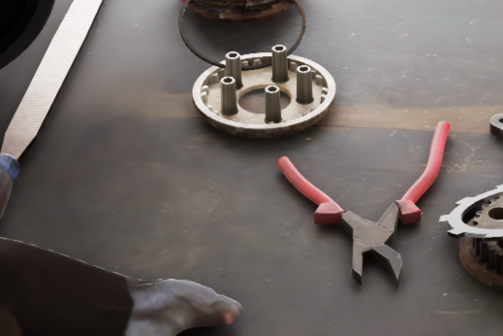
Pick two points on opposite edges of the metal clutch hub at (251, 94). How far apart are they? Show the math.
Actual size ≈ 10.9 cm
Edges: (192, 103), (335, 82)
Size in the image = √((335 − 192)² + (103 − 82)²) = 145 px
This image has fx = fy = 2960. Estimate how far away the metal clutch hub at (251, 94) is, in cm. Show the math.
Distance = focal length × actual size ÷ size in the image = 2960 × 10.9 ÷ 145 = 222.5 cm
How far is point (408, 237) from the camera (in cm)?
206.4
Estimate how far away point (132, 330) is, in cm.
196.6
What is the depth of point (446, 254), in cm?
204.3
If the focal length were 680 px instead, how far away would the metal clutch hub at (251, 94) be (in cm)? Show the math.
Distance = focal length × actual size ÷ size in the image = 680 × 10.9 ÷ 145 = 51.1 cm
